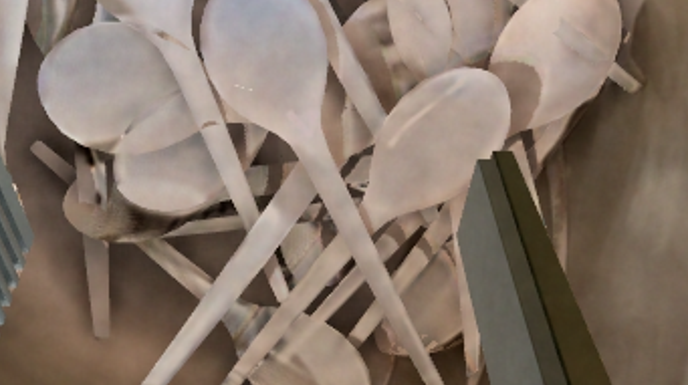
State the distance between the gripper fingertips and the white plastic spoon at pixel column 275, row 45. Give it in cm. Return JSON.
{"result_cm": 10.5}

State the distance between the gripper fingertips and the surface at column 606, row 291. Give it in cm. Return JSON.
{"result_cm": 17.0}

